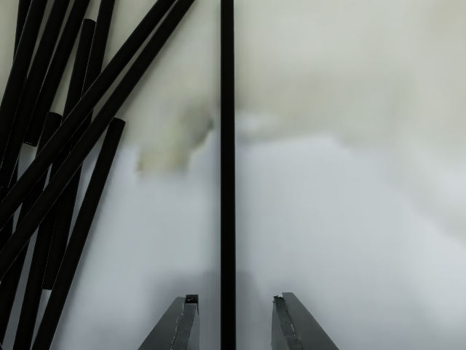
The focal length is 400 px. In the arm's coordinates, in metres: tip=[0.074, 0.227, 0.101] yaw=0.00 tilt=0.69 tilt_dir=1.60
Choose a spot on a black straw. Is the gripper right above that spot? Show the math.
Black straw: at (49, 152)
Where the gripper would land: (235, 310)
Error right in the picture ≈ -0.050 m
Error up in the picture ≈ 0.042 m
Picture right, in the arm's axes = (cos(yaw), sin(yaw)) = (cos(0.00), sin(0.00)) = (1.000, 0.000)
Picture up, in the arm's axes = (-sin(yaw), cos(yaw)) = (0.000, 1.000)
Move = error right × picture right + error up × picture up = -0.050 × (1.000, 0.000) + 0.042 × (0.000, 1.000) = (-0.050, 0.042) m
Target = tip + move = (0.074, 0.227) + (-0.050, 0.042) = (0.024, 0.269) m
Length of the move = √((-0.050)² + 0.042²) = 0.065 m
Lined up (within 0.02 m)? 0.065 ≥ 0.02, so no
